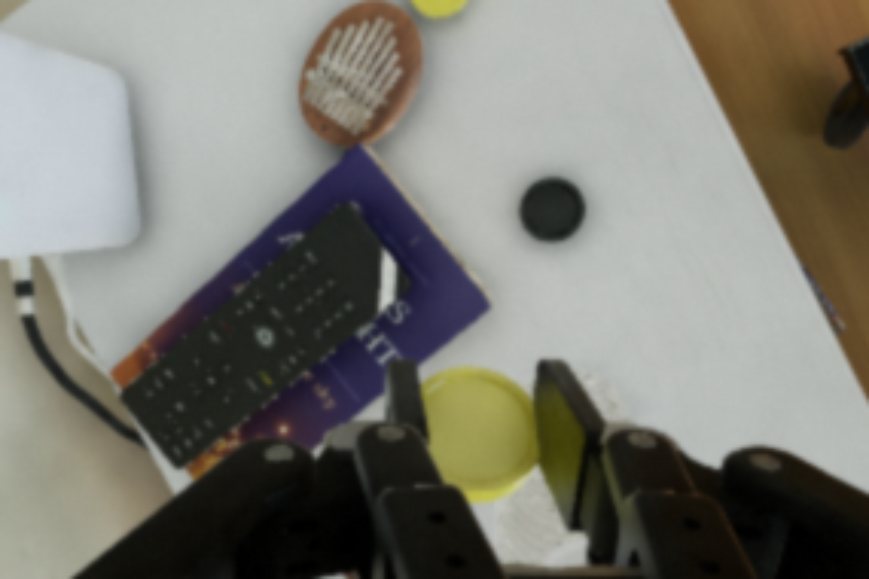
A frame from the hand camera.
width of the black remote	2.0 in.
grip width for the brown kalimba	2.2 in.
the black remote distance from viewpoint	14.9 in.
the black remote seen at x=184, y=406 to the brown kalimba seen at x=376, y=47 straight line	7.9 in.
